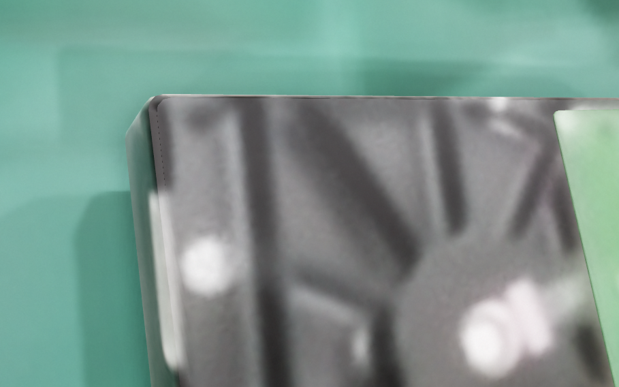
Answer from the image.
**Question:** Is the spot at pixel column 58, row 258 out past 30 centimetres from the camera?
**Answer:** no

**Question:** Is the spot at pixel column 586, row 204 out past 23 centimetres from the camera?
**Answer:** no

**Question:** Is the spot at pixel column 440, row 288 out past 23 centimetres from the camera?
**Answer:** no

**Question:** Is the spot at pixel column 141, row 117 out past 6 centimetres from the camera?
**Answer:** yes

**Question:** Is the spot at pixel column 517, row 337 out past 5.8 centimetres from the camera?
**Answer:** yes

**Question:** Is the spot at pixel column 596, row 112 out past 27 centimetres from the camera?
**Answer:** no

